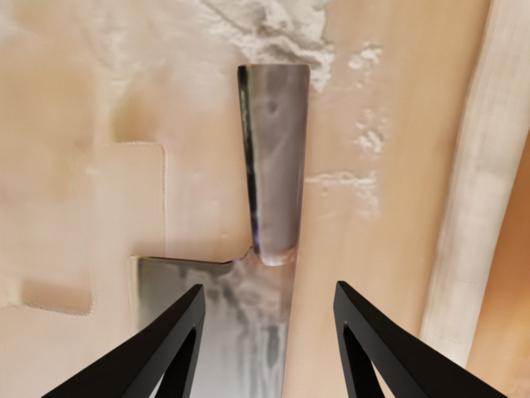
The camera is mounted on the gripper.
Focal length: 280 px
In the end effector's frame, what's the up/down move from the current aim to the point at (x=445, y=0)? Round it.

up by 11 cm

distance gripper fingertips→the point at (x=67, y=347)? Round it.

16 cm

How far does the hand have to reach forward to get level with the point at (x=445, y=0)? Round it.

8 cm

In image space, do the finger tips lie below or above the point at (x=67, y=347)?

above

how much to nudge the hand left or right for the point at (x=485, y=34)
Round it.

right by 10 cm

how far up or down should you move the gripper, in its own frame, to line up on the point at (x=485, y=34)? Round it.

up by 10 cm

